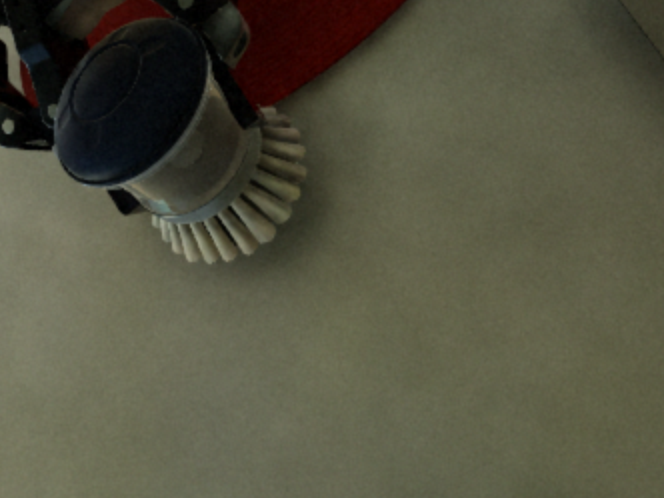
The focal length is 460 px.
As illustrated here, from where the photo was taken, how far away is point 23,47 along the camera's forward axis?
13.3 cm

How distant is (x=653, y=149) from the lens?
168 mm

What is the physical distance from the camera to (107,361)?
0.207m

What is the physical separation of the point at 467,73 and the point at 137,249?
16.8cm

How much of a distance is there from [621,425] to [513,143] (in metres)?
0.090

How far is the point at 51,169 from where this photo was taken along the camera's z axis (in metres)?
0.266

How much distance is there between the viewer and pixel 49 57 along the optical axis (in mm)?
137

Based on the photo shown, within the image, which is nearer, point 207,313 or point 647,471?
point 647,471

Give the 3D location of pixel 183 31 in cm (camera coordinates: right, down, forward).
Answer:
(-4.3, -6.3, 12.2)

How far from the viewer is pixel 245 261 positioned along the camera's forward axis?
0.656ft

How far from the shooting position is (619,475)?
0.147 metres

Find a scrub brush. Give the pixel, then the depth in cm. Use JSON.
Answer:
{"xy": [117, 117], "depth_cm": 11.3}

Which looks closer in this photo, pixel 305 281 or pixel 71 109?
pixel 71 109

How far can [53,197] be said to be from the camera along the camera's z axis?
0.256m

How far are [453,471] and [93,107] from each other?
0.150 m

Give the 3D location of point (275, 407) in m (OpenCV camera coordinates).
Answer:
(-0.024, 0.058, 0.177)

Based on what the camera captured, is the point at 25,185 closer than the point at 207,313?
No

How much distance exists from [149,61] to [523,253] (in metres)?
0.131
